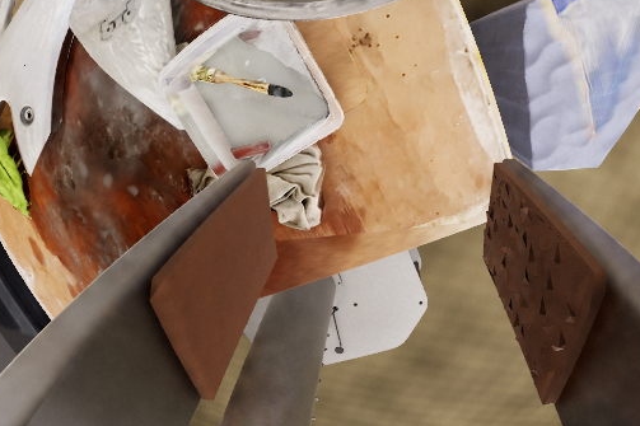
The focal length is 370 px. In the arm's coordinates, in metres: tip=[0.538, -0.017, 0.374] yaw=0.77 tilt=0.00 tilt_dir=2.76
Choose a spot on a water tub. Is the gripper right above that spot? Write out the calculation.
Water tub: at (281, 118)
Spot straight below the gripper: (381, 88)
Error right in the picture ≈ -0.120 m
Error up in the picture ≈ -0.031 m
Picture right, in the arm's axes = (cos(yaw), sin(yaw)) = (cos(0.77), sin(0.77)) = (0.718, 0.696)
Picture up, in the arm's axes = (-sin(yaw), cos(yaw)) = (-0.696, 0.718)
Move = error right × picture right + error up × picture up = -0.120 × (0.718, 0.696) + (-0.031) × (-0.696, 0.718) = (-0.065, -0.106) m
Target = tip + move = (0.538, -0.017) + (-0.065, -0.106) = (0.473, -0.123) m
Length of the move = √((-0.065)² + (-0.106)²) = 0.124 m
Lined up (within 0.02 m)? 0.124 ≥ 0.02, so no
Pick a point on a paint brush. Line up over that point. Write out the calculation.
Paint brush: at (201, 71)
Spot straight below the gripper: (381, 88)
Error right in the picture ≈ -0.220 m
Error up in the picture ≈ 0.038 m
Picture right, in the arm's axes = (cos(yaw), sin(yaw)) = (cos(0.77), sin(0.77)) = (0.718, 0.696)
Picture up, in the arm's axes = (-sin(yaw), cos(yaw)) = (-0.696, 0.718)
Move = error right × picture right + error up × picture up = -0.220 × (0.718, 0.696) + 0.038 × (-0.696, 0.718) = (-0.184, -0.126) m
Target = tip + move = (0.538, -0.017) + (-0.184, -0.126) = (0.354, -0.143) m
Length of the move = √((-0.184)² + (-0.126)²) = 0.223 m
Lined up already (within 0.02 m)? 0.223 ≥ 0.02, so no
